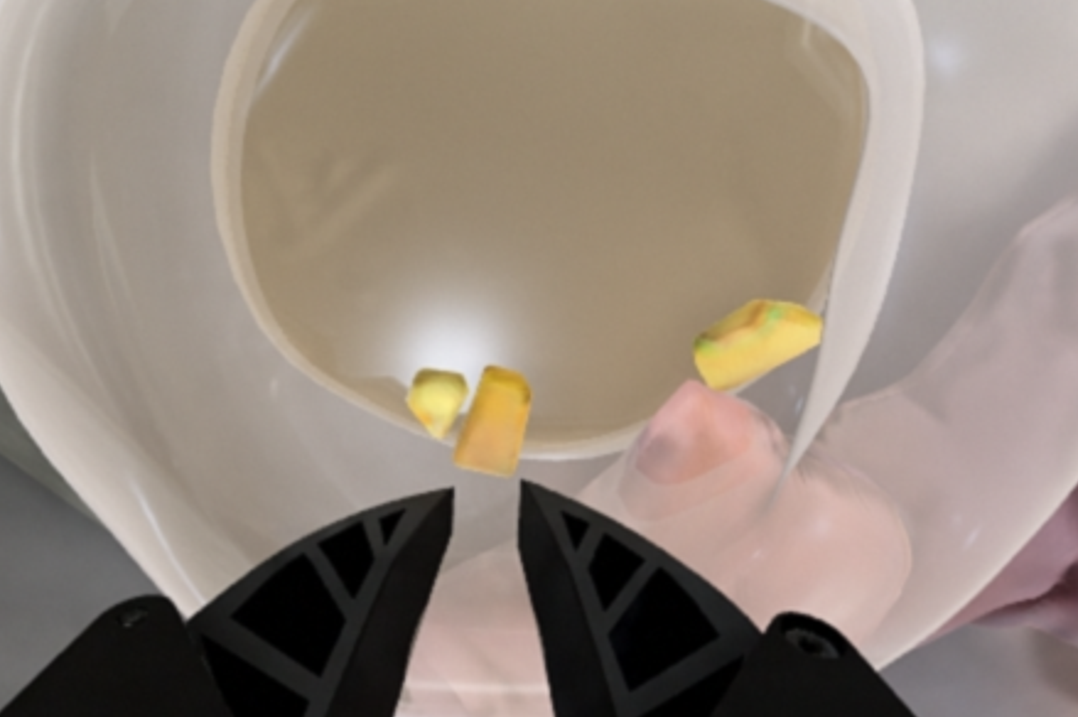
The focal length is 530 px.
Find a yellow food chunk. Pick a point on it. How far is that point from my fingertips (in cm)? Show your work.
Where the fingertips would meet: at (484, 514), depth ≈ 11.7 cm
Yellow food chunk: at (475, 450), depth ≈ 13.3 cm
Ahead = object depth - fingertip depth = 13.3 - 11.7 = 1.6 cm
Right of the fingertips ≈ -0.3 cm
Down from the fingertips ≈ -0.8 cm
Distance = √(ahead² + right² + down²) = √(1.6² + (-0.3)² + (-0.8)²) = 1.8 cm
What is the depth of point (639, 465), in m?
0.131
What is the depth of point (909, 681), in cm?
19.4
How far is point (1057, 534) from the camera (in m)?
0.108
